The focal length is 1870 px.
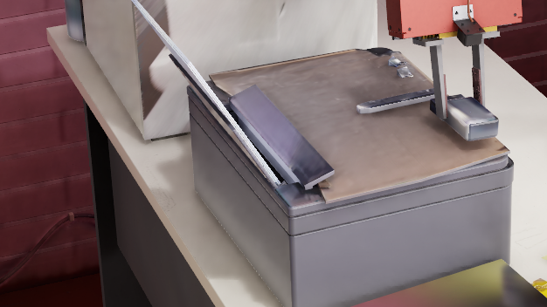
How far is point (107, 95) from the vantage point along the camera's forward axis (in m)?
2.836

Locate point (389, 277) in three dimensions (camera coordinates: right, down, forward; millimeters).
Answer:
(141, 152, 2275)

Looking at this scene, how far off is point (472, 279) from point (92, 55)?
0.929 metres

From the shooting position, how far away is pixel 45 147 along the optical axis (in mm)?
3655

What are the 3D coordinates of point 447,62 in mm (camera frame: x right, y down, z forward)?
(270, -141, 2892)

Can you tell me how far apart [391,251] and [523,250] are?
212 millimetres

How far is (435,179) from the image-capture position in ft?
7.338

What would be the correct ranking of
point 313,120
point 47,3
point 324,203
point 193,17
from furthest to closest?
1. point 47,3
2. point 193,17
3. point 313,120
4. point 324,203

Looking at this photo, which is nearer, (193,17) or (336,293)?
(336,293)

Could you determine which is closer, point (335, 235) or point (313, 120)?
point (335, 235)

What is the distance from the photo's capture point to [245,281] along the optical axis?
2.339 m

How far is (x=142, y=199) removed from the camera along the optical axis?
2.958 m

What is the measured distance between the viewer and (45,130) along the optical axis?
3640mm

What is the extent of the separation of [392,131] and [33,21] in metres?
1.363

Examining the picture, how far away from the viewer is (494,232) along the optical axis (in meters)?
2.305

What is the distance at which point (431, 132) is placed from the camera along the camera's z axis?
2326 mm

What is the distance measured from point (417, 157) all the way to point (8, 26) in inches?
56.85

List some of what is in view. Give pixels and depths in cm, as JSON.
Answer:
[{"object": "small rectangular block", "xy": [487, 126], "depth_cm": 226.1}, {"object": "long slim bar", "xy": [375, 105], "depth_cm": 237.8}, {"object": "white paper", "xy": [208, 92], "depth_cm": 215.0}]
